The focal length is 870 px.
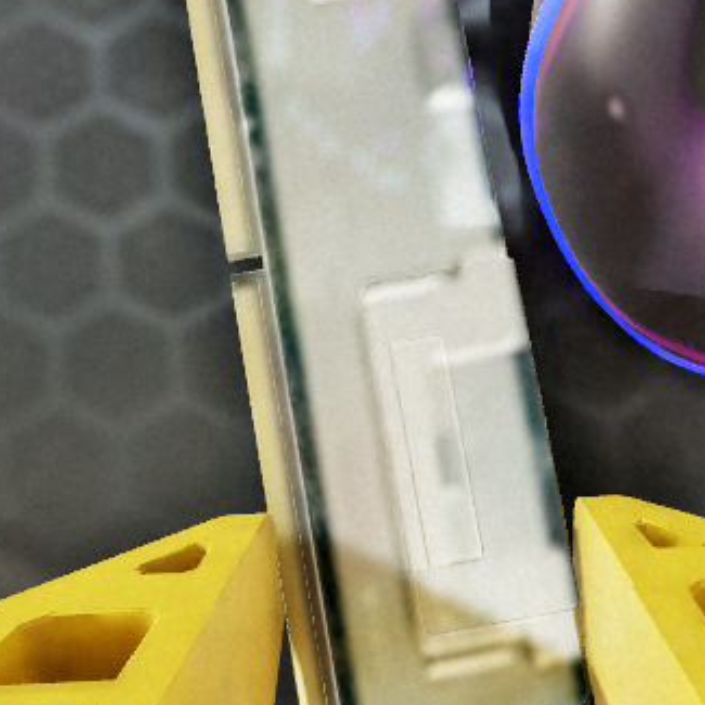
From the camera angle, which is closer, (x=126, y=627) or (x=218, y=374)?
(x=126, y=627)

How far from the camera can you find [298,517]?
9.8cm

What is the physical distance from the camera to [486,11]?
0.324 feet

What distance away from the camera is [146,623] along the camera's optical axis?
0.251 feet

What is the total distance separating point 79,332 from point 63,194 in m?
0.017

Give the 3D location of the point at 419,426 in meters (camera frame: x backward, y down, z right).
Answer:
(-0.095, 0.008, 0.007)

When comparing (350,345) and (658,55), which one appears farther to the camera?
(350,345)

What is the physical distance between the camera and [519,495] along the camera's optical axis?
0.307ft

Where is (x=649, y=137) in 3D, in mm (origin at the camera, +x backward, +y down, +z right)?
(-77, -20, 28)

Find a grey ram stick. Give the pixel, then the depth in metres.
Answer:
(378,100), 0.093 metres

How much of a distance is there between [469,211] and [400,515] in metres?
0.033

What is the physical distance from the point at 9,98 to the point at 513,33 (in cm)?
6.1

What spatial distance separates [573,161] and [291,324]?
0.113 ft

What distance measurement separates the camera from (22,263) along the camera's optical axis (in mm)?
106

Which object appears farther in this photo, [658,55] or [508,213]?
[508,213]

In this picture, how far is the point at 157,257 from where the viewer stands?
0.104m

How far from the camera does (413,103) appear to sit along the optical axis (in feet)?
0.305

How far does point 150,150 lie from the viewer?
10.4cm
